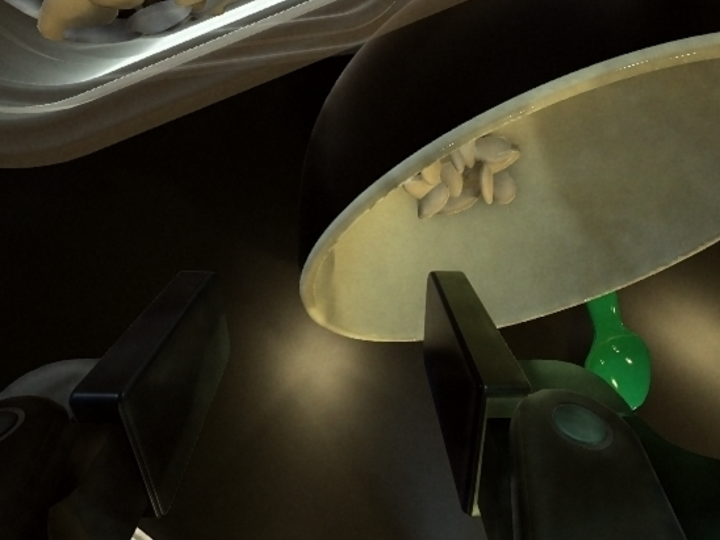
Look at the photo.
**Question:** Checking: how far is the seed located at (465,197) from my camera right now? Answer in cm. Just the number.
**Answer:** 14.5

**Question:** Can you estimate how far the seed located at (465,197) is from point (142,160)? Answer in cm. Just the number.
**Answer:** 11.1

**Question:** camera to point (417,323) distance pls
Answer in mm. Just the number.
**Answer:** 139

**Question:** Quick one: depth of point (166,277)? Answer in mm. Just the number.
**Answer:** 156

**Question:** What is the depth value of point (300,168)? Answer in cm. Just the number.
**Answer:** 14.6

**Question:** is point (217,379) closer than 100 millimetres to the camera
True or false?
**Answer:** True.

